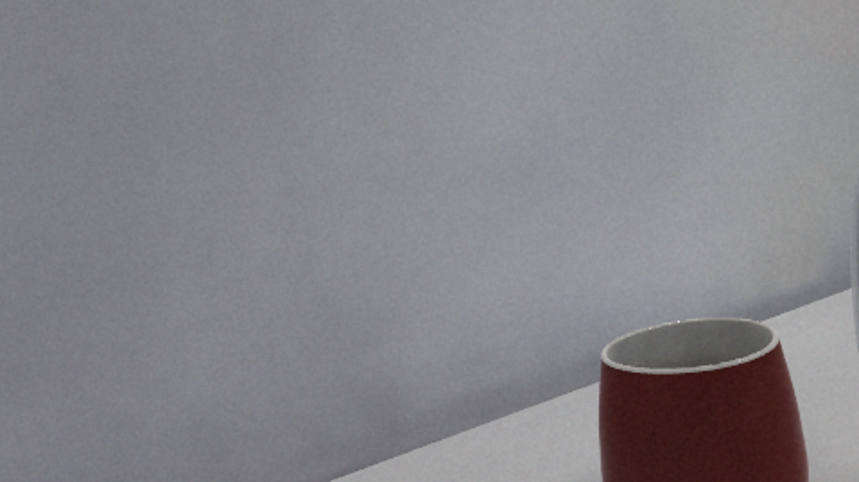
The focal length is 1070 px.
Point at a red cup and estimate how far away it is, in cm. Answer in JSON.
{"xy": [678, 472], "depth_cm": 44.8}
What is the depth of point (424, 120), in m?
0.670
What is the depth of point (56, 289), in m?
0.553
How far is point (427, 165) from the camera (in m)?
0.674
